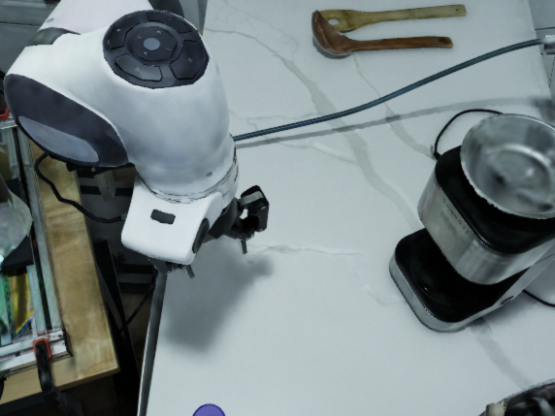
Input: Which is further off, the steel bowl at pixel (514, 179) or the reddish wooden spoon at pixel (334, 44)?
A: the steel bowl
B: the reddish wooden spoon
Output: B: the reddish wooden spoon
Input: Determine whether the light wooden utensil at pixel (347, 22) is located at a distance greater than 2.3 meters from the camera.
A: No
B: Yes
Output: A: No
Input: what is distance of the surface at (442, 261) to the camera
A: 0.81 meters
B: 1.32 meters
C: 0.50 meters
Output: A: 0.81 meters
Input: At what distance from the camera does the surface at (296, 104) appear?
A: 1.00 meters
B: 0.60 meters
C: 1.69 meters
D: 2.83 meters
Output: A: 1.00 meters
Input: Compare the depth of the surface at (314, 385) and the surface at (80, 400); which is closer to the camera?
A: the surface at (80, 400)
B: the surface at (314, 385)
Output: B: the surface at (314, 385)
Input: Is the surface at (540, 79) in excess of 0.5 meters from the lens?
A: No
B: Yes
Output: B: Yes
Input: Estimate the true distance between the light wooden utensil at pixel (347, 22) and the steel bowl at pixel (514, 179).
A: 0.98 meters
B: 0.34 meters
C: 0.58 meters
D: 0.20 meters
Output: C: 0.58 meters
